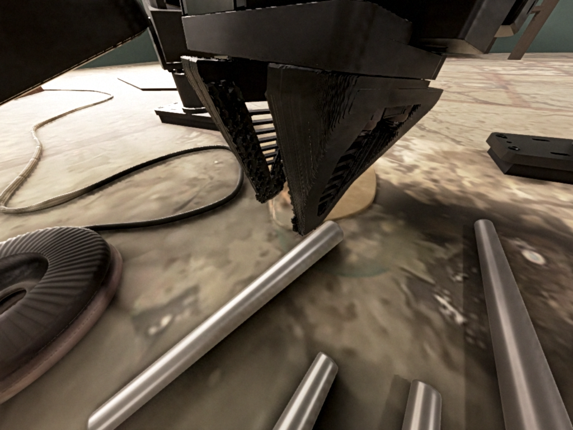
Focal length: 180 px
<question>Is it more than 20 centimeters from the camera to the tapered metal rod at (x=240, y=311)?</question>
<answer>No.</answer>
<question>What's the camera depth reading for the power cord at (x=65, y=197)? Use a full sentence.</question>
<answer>Seen from the camera, the power cord at (x=65, y=197) lies at a depth of 19.0 centimeters.</answer>
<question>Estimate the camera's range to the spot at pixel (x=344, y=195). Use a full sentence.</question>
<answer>The range from the camera to the spot at pixel (x=344, y=195) is 18.3 centimeters.</answer>
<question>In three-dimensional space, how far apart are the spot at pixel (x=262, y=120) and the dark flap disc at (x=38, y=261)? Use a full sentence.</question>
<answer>distance from the spot at pixel (x=262, y=120) to the dark flap disc at (x=38, y=261) is roughly 17.7 centimeters</answer>
